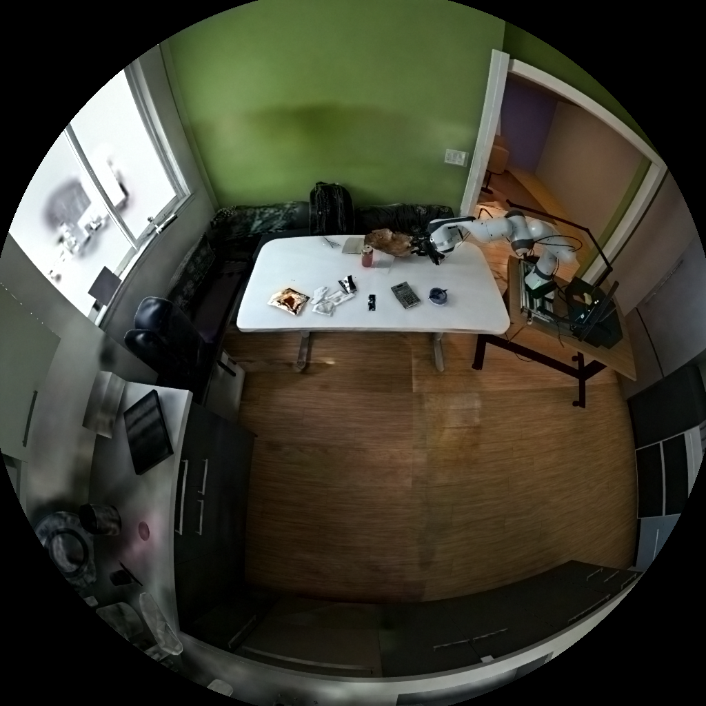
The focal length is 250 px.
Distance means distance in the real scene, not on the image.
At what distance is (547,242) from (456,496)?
161.2 cm

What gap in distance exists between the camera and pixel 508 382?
1784 millimetres

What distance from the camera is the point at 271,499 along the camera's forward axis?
4.738ft

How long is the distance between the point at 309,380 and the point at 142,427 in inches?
48.87

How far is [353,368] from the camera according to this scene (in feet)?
6.234

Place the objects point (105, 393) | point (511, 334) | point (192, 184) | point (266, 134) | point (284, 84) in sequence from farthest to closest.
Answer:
point (511, 334) → point (192, 184) → point (266, 134) → point (284, 84) → point (105, 393)

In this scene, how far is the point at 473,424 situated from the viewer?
165.3 centimetres

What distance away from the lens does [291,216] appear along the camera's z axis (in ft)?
5.956

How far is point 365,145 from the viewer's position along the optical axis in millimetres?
1403

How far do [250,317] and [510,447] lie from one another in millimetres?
1965

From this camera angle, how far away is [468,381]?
5.930 feet

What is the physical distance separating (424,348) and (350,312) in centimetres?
94.5

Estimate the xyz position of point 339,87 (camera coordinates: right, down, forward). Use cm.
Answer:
(-8.9, -175.4, 99.3)

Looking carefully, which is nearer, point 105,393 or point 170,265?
point 105,393

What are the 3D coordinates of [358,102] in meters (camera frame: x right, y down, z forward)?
(0.039, -1.689, 1.097)

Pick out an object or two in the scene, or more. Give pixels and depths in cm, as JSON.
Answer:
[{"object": "black backpack", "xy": [334, 216], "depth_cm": 162.1}, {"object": "dark square panel", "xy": [100, 287], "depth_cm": 88.7}, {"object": "crumpled snack wrapper", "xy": [281, 299], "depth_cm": 126.3}, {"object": "brown wooden bowl", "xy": [390, 240], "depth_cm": 147.8}]

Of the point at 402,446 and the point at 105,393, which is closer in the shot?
the point at 105,393

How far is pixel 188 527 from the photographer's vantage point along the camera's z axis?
749 mm
